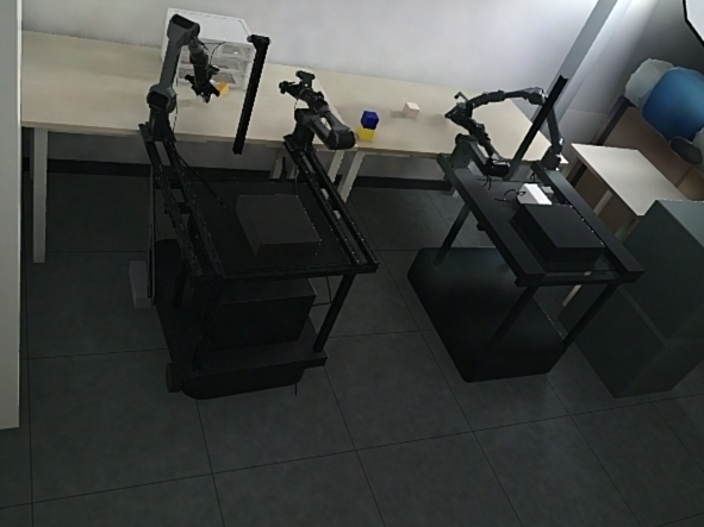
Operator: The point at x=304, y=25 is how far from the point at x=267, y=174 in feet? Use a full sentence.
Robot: The straight-line distance between the point at x=267, y=174 and the point at x=304, y=25 is 3.0 ft.
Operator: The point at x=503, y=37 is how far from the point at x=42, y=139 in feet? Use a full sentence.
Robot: The straight-line distance between the point at x=42, y=139 and the point at x=503, y=37 is 8.2 ft.
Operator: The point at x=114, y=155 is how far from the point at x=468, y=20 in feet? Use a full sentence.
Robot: The straight-line distance between the point at x=468, y=20 and the point at x=114, y=155 is 6.6 ft.
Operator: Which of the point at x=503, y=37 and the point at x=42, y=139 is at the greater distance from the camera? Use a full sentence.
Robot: In this photo, of the point at x=503, y=37 and the point at x=42, y=139, the more distant one is the point at x=503, y=37.
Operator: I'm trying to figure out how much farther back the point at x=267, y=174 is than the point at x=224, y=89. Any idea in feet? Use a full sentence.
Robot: Along the optical axis, the point at x=267, y=174 is offset behind the point at x=224, y=89 by 2.9 ft.
